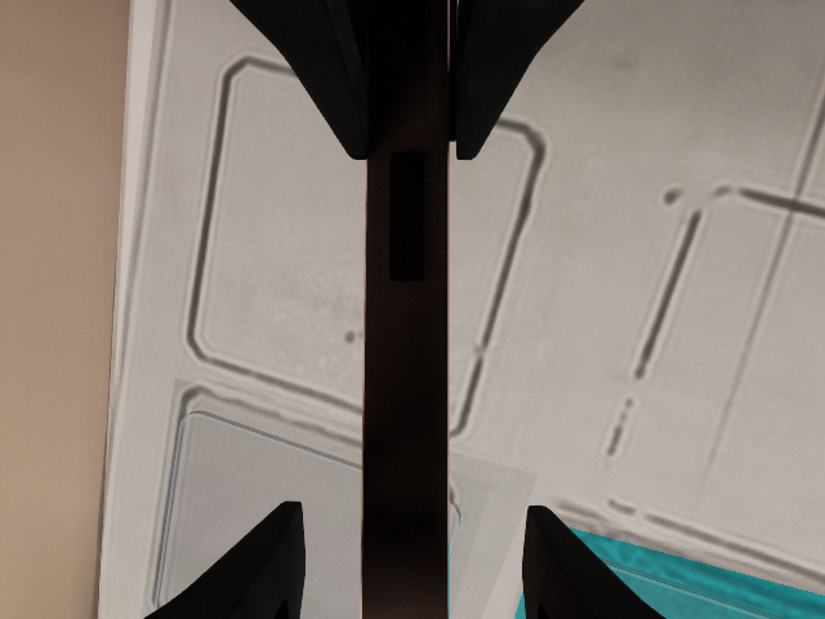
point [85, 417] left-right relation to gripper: Left
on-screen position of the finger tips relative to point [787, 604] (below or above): Above
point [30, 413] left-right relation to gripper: Left
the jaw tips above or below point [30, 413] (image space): Below
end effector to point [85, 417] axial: 16.5 cm
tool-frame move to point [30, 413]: Left: 17.3 cm, down: 9.0 cm and forward: 17.2 cm
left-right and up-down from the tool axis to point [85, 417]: Left: 14.5 cm and down: 8.8 cm
